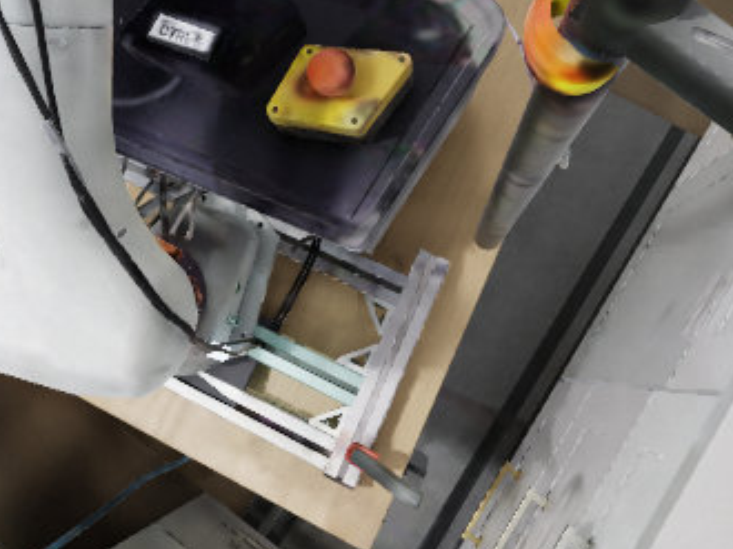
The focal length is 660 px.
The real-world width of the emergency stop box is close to 117 millimeters.
